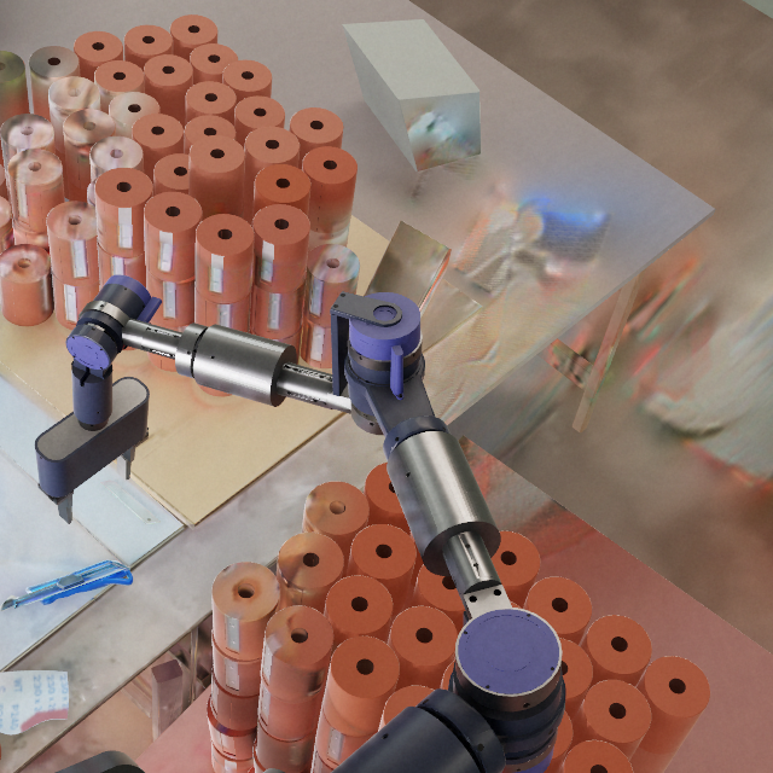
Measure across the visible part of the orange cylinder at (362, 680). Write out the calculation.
Physical span ≈ 12.3 cm
Opposite edges: (351, 735), (371, 636)
Span in the image = √((371 − 351)² + (735 − 636)²) = 101 px
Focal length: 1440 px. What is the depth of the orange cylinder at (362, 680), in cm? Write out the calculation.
Distance from the camera = focal length × physical span / span in the image = 1440 × 12.3 / 101 = 175.4 cm
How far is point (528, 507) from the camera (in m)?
2.40
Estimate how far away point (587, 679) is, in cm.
164.9
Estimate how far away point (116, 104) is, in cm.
224.4
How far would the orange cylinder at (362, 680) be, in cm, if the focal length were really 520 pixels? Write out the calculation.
Distance from the camera = focal length × physical span / span in the image = 520 × 12.3 / 101 = 63.3 cm
